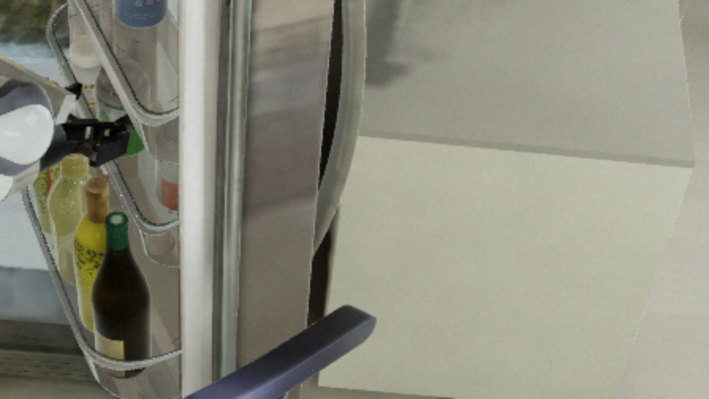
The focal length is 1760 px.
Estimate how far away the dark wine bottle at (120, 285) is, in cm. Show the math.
Real size ~ 6.7 cm
Opposite edges: (93, 285), (148, 285)
Size in pixels = 148 - 93 = 55 px
Distance = focal length * real size / size in pixels = 1760 * 6.7 / 55 = 214.4 cm
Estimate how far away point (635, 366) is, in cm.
317.9
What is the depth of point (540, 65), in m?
2.73
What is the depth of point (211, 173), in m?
1.98
